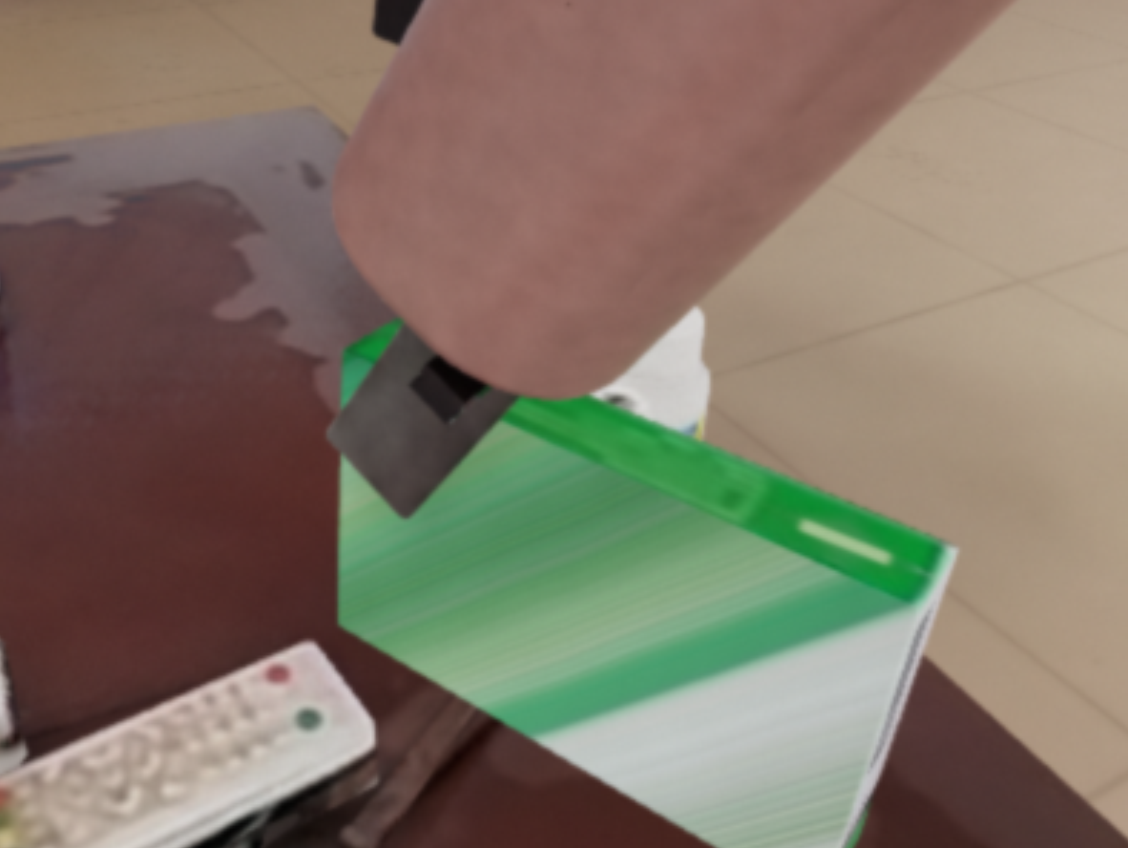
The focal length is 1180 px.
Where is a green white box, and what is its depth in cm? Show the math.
Location: (536, 585)
Edges: (340, 501), (895, 729)
Span in the image = √((895 − 340)² + (729 − 501)²) = 600 px
True span ≈ 12.4 cm
Depth = focal length × true span ÷ span in the image = 1180 × 12.4 ÷ 600 = 24.4 cm
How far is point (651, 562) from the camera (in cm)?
22.5
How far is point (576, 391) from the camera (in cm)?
15.0
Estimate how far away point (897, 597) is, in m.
0.197
